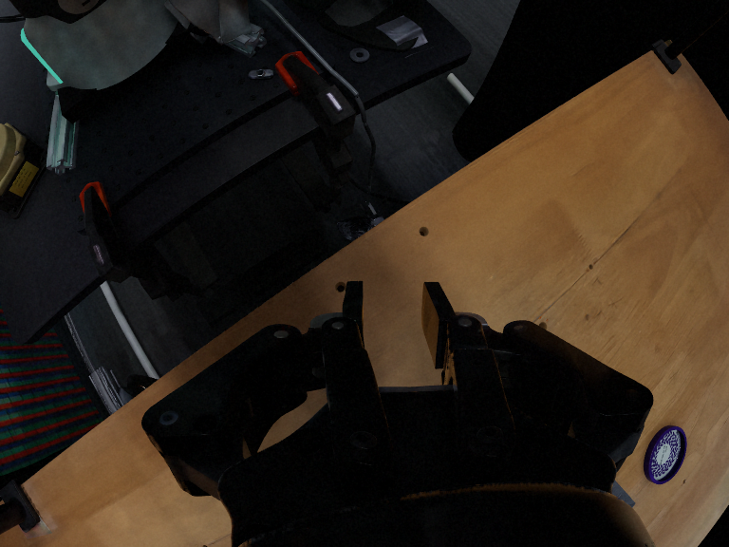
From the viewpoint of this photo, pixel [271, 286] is 107.3 cm away.
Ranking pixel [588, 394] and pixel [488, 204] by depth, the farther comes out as pixel [488, 204].
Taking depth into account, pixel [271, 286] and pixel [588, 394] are 104.5 cm apart.
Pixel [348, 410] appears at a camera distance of 7.8 cm.
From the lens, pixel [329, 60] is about 32.4 cm away.
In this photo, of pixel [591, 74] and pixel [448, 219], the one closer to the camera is pixel [448, 219].
